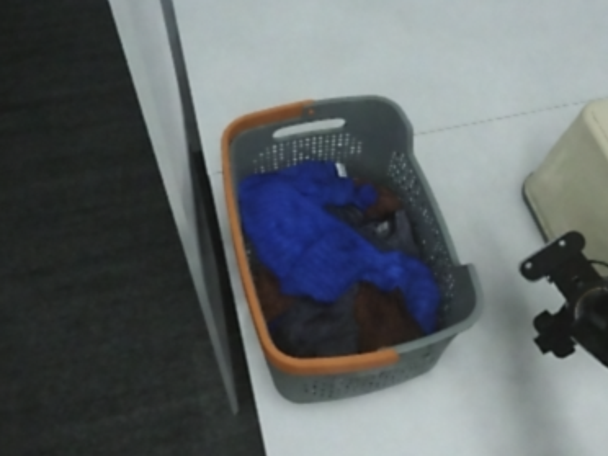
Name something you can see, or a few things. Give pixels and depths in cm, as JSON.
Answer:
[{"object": "grey perforated basket", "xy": [384, 120], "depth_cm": 86.1}, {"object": "blue towel", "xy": [286, 234], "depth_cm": 84.5}, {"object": "grey towel", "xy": [378, 236], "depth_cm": 86.6}]

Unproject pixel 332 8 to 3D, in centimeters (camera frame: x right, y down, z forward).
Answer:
(6.3, -47.5, 123.3)

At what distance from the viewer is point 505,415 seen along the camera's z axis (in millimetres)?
811

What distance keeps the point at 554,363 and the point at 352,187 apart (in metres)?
0.382

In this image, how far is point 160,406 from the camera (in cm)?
155.1

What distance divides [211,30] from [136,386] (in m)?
0.918

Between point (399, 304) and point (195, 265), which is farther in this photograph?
point (195, 265)

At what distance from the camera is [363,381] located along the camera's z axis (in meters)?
0.750

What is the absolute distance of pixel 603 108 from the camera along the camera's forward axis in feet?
2.646

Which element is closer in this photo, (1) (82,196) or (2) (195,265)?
(2) (195,265)

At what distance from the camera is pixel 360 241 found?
848 mm

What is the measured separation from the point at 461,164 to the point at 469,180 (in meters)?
0.036

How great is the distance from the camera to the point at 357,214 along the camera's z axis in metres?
0.880

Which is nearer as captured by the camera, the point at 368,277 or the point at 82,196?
the point at 368,277

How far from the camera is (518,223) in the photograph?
964mm

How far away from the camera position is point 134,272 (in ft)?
5.690

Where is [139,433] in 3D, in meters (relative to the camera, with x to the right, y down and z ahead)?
(-0.392, 0.487, 1.518)

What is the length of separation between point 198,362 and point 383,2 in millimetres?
1015
